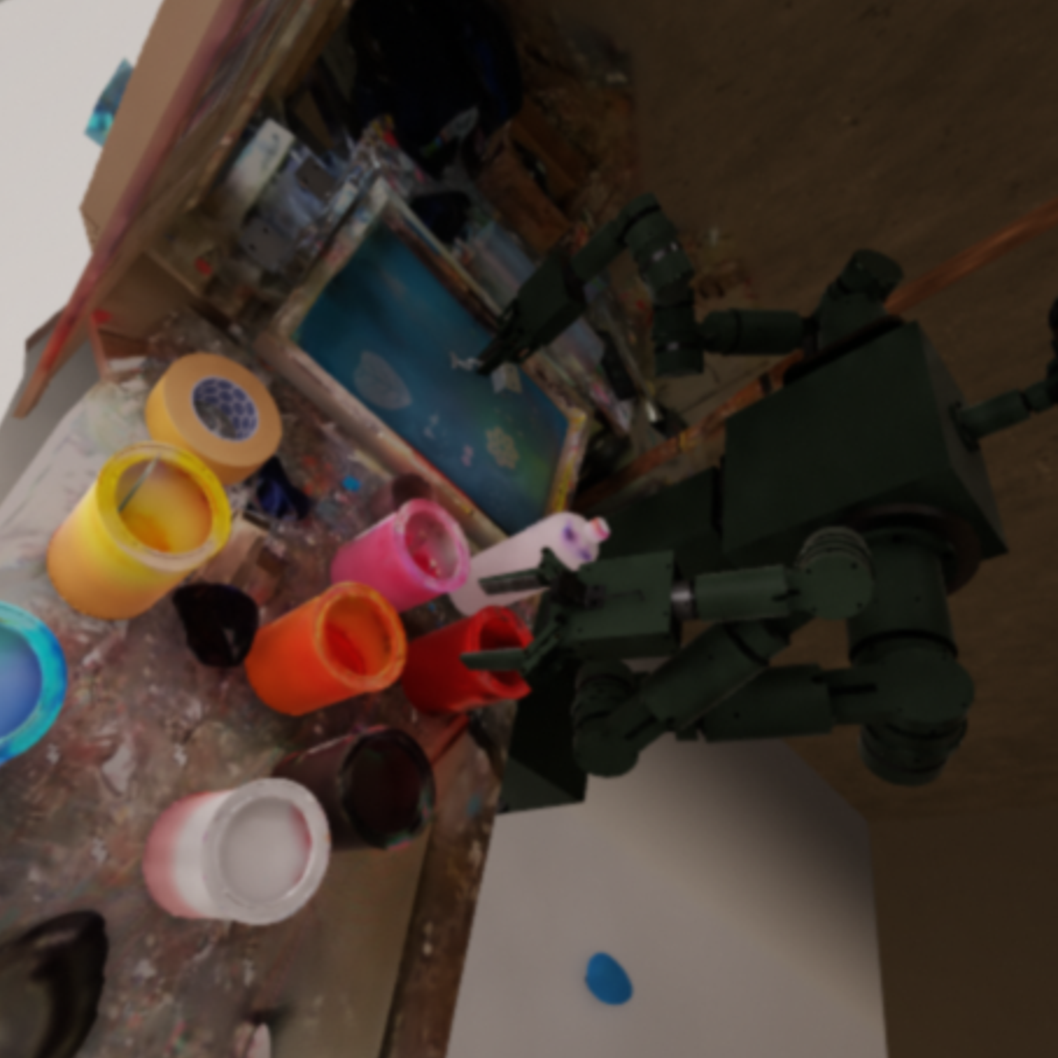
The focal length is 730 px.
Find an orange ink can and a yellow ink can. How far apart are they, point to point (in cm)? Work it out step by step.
Orange ink can: pixel (322, 658), depth ≈ 68.3 cm
Yellow ink can: pixel (164, 513), depth ≈ 64.2 cm
Gap across the image ≈ 18.6 cm
Depth gap = 68.3 − 64.2 = 4.1 cm
Total distance = √(gap across the image² + depth gap²) = √(18.6² + 4.1²) = 19.0 cm
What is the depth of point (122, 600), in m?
0.658
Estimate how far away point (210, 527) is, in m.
0.669
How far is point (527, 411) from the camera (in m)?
1.297
